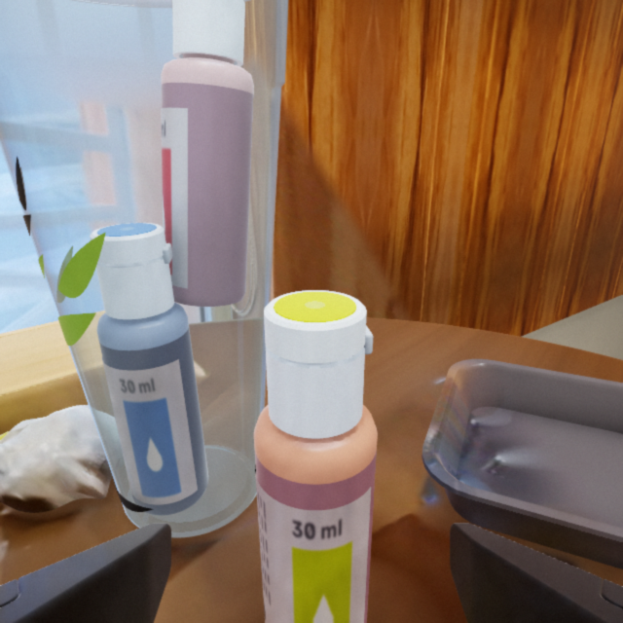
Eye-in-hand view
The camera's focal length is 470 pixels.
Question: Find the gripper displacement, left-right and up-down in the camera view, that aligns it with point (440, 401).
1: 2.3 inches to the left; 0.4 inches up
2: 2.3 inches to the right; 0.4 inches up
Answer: 2

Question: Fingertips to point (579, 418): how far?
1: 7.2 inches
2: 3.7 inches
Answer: 1

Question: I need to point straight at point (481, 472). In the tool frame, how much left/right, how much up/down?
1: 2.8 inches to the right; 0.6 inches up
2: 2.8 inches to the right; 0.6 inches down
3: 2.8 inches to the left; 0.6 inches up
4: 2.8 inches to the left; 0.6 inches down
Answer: 2

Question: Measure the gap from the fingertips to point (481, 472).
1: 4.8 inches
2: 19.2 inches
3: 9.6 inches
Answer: 1

